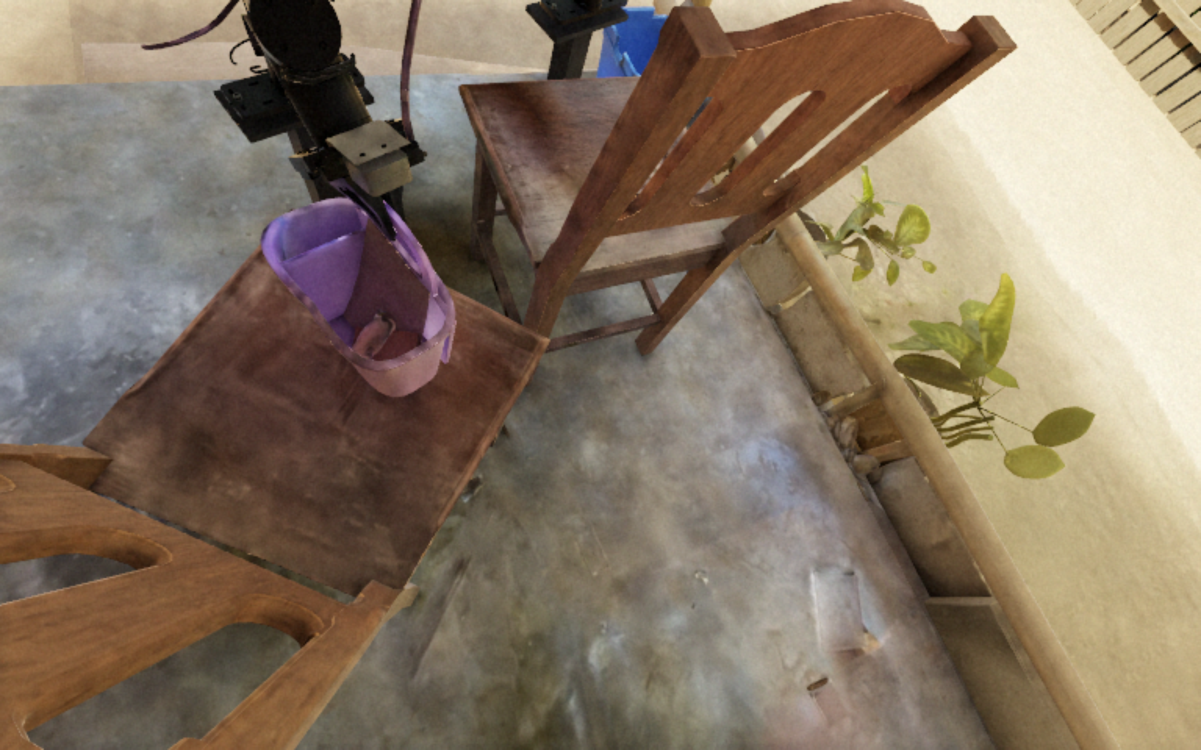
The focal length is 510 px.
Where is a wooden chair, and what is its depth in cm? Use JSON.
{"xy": [648, 214], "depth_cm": 73.3}
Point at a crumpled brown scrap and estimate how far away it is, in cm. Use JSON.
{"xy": [377, 324], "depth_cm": 62.3}
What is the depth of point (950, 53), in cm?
54.3
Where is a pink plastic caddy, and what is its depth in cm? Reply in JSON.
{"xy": [315, 242], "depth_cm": 60.5}
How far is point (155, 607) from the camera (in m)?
0.347
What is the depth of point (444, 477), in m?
0.688
